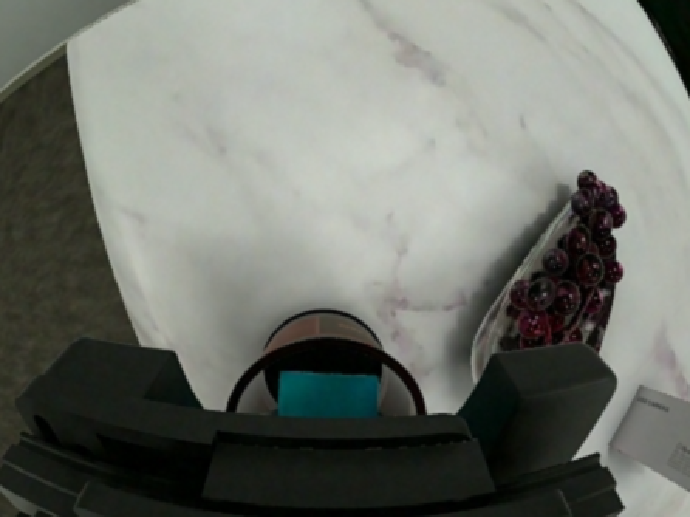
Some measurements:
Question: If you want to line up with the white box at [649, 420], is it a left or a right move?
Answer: right

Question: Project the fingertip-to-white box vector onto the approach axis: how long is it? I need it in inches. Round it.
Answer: about 1 in

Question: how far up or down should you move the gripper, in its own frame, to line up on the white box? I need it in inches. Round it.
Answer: 4 in down

